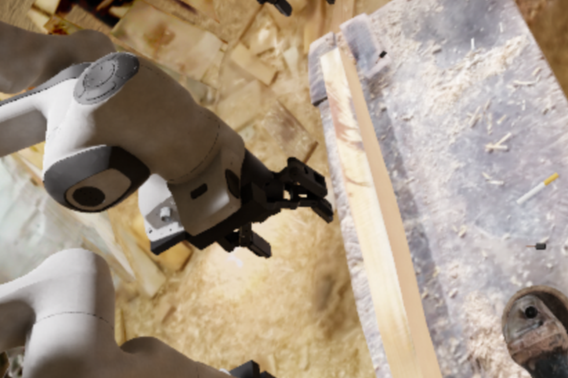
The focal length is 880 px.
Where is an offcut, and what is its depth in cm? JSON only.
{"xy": [181, 37], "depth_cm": 254.9}
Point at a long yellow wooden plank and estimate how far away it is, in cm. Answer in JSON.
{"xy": [402, 340], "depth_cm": 117.3}
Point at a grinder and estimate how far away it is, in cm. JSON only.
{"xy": [527, 322], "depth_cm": 108.3}
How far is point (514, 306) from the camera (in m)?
1.103
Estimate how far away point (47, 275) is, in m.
1.130
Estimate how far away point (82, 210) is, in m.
0.903
